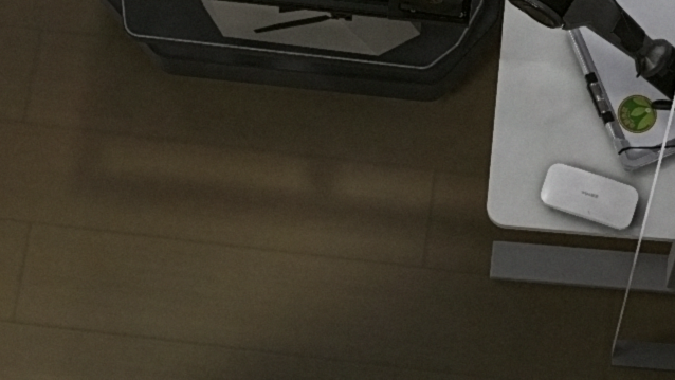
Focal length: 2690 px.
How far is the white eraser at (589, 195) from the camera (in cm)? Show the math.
True size ≈ 13.0 cm
Edge pixels: (545, 181), (634, 211)
Size in the image = √((634 - 545)² + (211 - 181)²) = 94 px
Depth = focal length × true size / size in the image = 2690 × 13.0 / 94 = 372.0 cm
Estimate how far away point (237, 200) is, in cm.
449.0
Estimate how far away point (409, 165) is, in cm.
451.6
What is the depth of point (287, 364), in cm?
439.7
